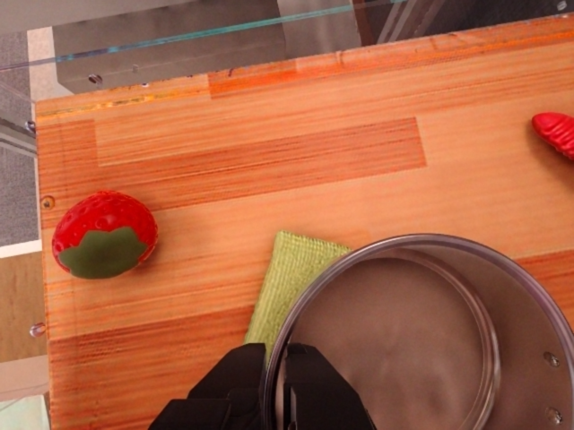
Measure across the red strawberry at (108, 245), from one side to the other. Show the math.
Actual span ≈ 3.7 cm
Edge pixels: (83, 199), (123, 273)
Span in pixels = sqrt((123 - 83)^2 + (273 - 199)^2) = 84 px
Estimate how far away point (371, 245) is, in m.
0.075
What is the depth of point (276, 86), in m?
0.151
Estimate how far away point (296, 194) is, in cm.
14.4
